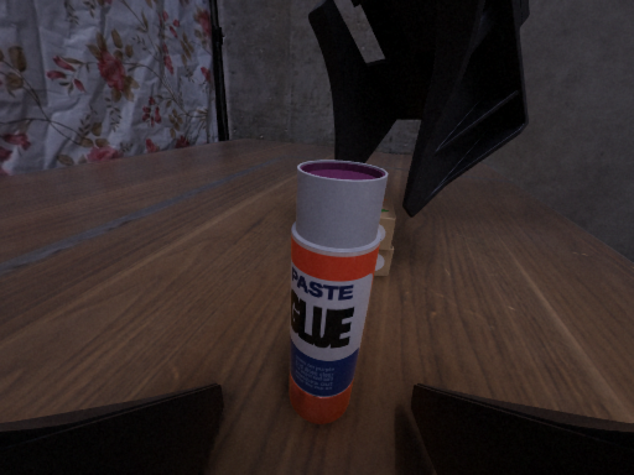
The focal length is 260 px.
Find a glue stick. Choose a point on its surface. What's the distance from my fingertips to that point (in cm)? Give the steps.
Where the fingertips would meet: pixel (317, 393), depth: about 9.8 cm
Glue stick: pixel (342, 259), depth: about 6.6 cm
Ahead = object depth - fingertip depth = 6.6 - 9.8 = -3.2 cm
Right of the fingertips: about 0.6 cm
Down from the fingertips: about -5.4 cm
Straight-line distance = sqrt(ahead^2 + right^2 + down^2) = sqrt((-3.2)^2 + 0.6^2 + (-5.4)^2) = 6.3 cm
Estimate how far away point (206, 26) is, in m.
0.664
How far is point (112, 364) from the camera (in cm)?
11.9
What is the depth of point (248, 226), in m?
0.257
